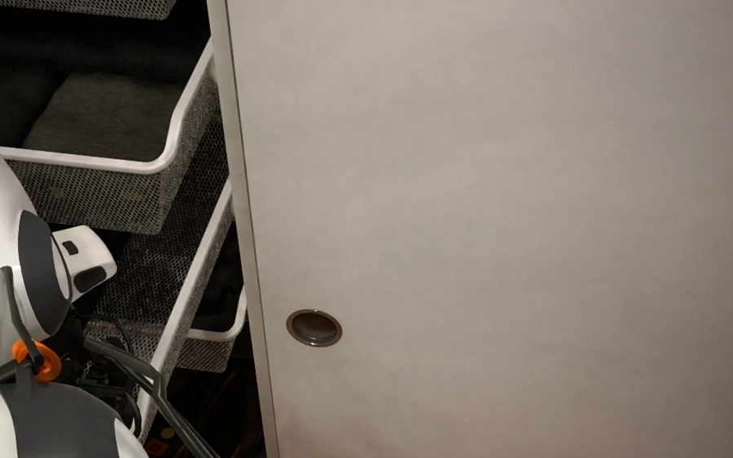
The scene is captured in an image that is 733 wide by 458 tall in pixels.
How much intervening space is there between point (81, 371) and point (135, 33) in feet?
1.518

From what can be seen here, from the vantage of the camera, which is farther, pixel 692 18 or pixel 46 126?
pixel 46 126

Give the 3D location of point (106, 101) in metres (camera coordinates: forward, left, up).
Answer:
(1.123, 0.289, 0.142)

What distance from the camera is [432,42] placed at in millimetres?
825

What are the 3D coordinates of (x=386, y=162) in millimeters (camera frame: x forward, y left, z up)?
(921, -18, 60)

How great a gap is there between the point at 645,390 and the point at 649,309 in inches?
5.07

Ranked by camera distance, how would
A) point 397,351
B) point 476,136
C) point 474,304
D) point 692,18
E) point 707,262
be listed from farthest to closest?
point 397,351 → point 474,304 → point 707,262 → point 476,136 → point 692,18

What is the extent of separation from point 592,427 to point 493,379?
5.19 inches

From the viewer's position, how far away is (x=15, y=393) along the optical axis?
0.450 m

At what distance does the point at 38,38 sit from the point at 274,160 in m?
0.422

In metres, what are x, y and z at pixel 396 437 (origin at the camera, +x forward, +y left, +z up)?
(1.215, -0.036, -0.250)

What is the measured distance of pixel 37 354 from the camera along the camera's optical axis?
0.451 m

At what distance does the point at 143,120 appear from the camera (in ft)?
3.578

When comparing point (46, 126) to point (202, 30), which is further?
point (202, 30)

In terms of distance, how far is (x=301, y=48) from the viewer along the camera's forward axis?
0.849 meters

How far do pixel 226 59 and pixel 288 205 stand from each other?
159mm

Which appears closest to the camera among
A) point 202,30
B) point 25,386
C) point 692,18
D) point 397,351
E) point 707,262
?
point 25,386

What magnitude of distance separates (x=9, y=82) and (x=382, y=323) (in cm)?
49.8

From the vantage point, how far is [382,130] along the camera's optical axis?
2.939ft

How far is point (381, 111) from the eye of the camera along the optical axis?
0.882 metres

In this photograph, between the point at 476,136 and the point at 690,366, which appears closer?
the point at 476,136

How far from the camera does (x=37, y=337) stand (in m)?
0.800

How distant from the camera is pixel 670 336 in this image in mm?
1020
